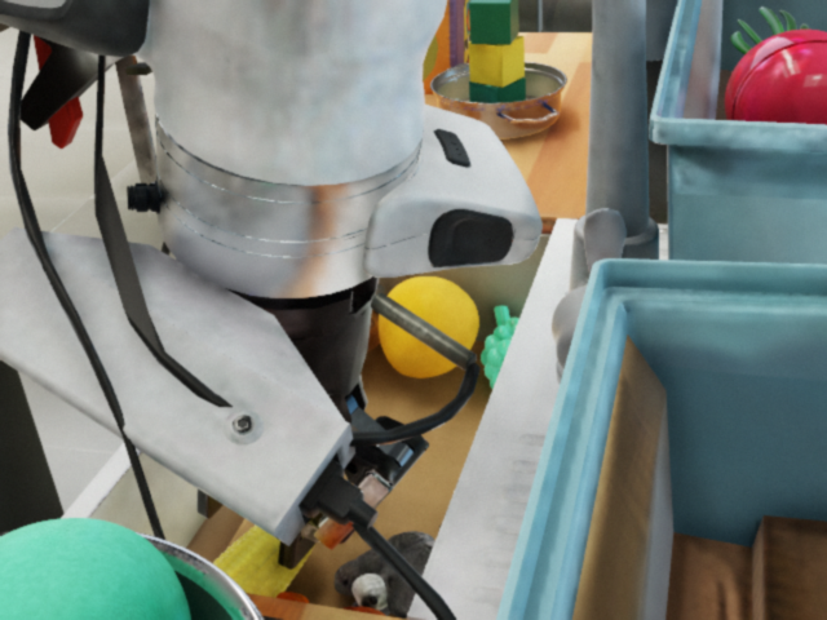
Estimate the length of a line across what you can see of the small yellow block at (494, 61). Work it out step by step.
True size: about 4.0 cm
Endpoints: (469, 61), (524, 61)
Size in the image = 524 - 469 = 55 px
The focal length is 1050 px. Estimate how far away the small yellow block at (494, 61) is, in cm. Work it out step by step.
Distance from the camera = focal length * true size / size in the image = 1050 * 4.0 / 55 = 76.4 cm
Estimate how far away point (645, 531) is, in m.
0.186
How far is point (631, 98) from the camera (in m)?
0.406
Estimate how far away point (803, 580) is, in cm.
21.3
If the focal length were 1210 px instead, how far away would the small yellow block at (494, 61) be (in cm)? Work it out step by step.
Distance from the camera = focal length * true size / size in the image = 1210 * 4.0 / 55 = 88.0 cm
